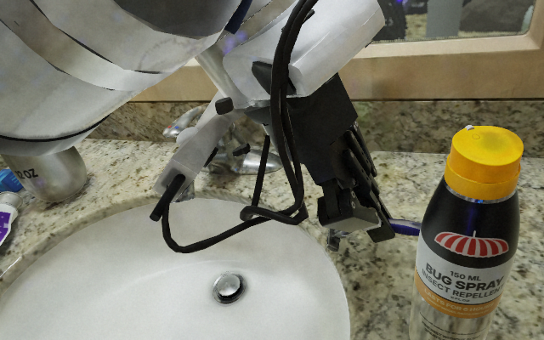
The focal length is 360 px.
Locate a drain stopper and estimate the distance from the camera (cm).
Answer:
(227, 283), 55.0 cm

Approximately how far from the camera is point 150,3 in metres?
0.12

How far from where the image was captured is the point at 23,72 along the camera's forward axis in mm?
148

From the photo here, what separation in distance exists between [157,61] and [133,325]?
1.552ft

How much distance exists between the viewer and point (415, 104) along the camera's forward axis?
0.44 meters

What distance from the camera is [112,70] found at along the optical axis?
0.15m

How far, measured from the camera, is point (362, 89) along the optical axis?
449 millimetres

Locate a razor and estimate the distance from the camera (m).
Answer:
(408,228), 0.327 m

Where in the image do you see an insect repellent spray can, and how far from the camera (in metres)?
(446, 274), 0.210 metres

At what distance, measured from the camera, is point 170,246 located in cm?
21.3

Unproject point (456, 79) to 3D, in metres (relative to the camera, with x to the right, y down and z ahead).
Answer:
(0.206, -0.101, 0.405)

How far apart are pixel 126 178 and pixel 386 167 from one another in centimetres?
38.6

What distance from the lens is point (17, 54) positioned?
142 millimetres

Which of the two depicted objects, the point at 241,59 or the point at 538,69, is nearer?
the point at 241,59

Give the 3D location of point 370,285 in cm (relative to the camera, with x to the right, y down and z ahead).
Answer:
(9.3, 10.9, 34.4)

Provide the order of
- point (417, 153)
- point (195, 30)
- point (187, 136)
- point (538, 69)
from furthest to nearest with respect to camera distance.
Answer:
point (417, 153)
point (538, 69)
point (187, 136)
point (195, 30)

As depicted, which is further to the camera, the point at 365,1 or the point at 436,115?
the point at 436,115

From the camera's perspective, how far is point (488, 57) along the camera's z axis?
0.38 metres

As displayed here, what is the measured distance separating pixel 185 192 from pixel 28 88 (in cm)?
26.0

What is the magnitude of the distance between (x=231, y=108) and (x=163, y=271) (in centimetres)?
45.0
